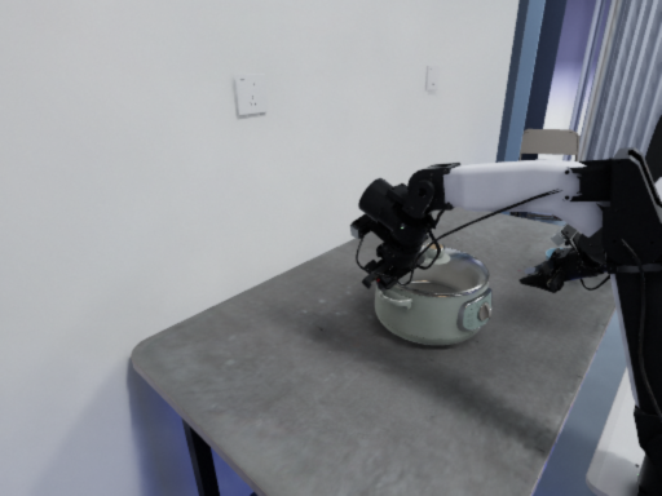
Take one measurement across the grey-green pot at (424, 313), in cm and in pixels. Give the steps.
Physical span: about 23.6 cm
Endpoints: (377, 316), (491, 311)
Span in pixels = sqrt((491 - 377)^2 + (316 - 311)^2) = 114 px
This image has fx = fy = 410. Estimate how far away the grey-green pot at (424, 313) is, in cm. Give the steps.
Distance = focal length * physical span / span in pixels = 410 * 23.6 / 114 = 84.9 cm
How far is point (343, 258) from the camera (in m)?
1.276
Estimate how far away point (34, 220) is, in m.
0.702
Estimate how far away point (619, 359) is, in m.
1.944
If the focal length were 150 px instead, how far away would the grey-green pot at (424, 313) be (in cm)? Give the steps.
Distance = focal length * physical span / span in pixels = 150 * 23.6 / 114 = 31.1 cm
